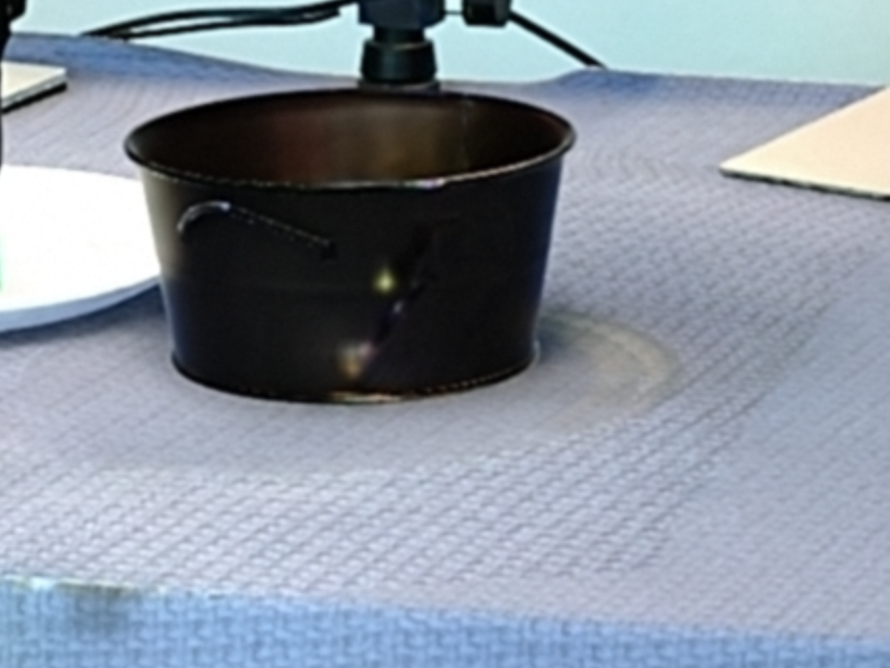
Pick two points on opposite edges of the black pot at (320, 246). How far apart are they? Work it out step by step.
Real span ≈ 14.9 cm
Opposite edges: (152, 246), (551, 246)
Span in the image = 551 - 152 = 399 px
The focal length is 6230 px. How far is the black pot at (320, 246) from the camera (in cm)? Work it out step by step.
Distance from the camera = focal length * real span / span in the image = 6230 * 14.9 / 399 = 232.6 cm
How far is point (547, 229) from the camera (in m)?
2.329
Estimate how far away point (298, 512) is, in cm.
216.6
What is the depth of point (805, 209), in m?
2.576
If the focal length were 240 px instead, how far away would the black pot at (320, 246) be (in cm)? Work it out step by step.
Distance from the camera = focal length * real span / span in the image = 240 * 14.9 / 399 = 9.0 cm
